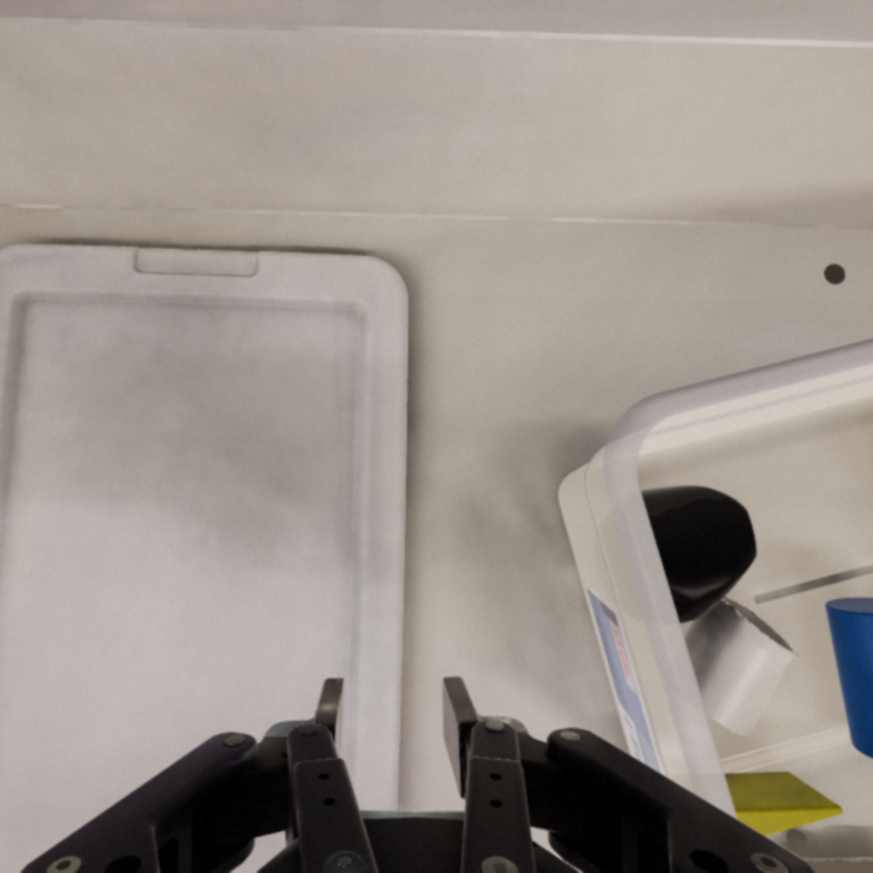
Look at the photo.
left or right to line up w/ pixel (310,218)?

Left.

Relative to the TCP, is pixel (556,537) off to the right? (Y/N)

Y.

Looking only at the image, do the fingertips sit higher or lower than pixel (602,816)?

Higher.

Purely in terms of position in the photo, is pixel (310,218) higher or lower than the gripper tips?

Higher.

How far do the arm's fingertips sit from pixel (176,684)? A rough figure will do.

11 centimeters.

